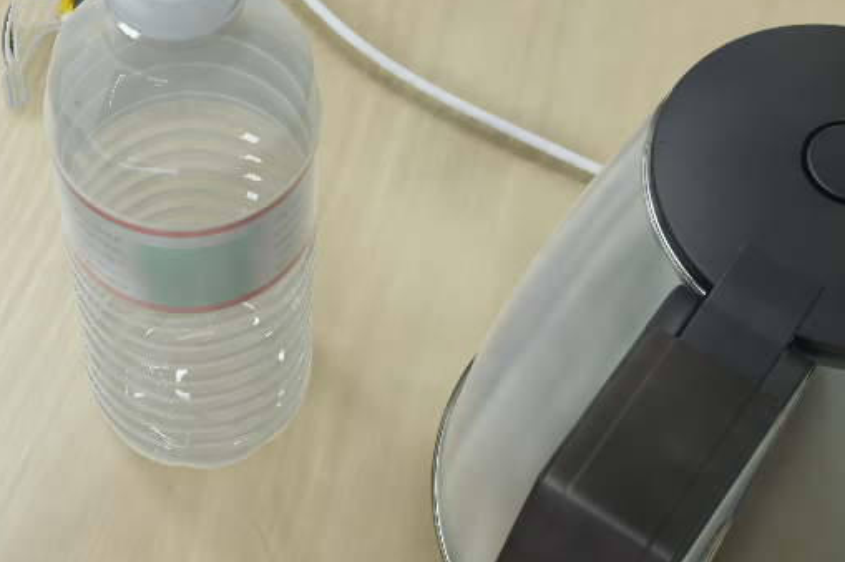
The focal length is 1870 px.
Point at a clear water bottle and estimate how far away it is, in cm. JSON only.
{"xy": [170, 254], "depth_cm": 42.9}
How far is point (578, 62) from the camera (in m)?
0.62
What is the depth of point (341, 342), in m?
0.56
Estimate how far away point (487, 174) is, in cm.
59.3
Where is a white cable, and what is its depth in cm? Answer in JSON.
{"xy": [450, 101], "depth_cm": 59.7}
